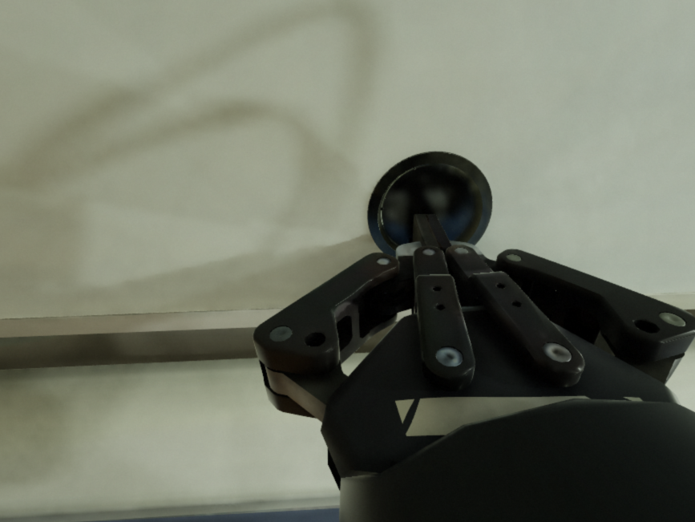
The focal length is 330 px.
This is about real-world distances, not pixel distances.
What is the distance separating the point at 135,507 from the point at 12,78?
199 mm

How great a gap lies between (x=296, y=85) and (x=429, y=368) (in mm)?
119

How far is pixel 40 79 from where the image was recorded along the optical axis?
0.450 feet

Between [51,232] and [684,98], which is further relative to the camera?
[51,232]

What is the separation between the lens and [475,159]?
14.7cm

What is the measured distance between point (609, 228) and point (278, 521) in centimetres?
22.9

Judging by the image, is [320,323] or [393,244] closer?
[320,323]

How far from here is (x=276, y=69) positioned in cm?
13.1

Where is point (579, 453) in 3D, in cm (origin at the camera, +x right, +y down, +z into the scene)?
(2.7, 2.2, 3.6)

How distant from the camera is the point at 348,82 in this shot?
13.3cm

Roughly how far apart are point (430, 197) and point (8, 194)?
19.5 cm

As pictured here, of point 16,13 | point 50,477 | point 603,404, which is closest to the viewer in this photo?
point 603,404

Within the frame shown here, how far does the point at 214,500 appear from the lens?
17.6cm

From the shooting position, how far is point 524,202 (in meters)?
0.156

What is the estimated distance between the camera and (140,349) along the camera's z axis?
0.289 m

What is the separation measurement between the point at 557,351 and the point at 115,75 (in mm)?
178

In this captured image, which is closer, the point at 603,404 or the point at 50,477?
the point at 603,404

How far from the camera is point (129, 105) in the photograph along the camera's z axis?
0.141m

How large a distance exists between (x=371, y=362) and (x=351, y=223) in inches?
3.64

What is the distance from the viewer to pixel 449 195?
6.32 inches

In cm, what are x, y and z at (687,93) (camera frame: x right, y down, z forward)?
(14.6, -7.2, 12.9)

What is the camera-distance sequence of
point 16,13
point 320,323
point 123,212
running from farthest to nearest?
point 123,212 → point 16,13 → point 320,323

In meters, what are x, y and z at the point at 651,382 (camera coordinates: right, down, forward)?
(0.072, 0.029, 0.073)
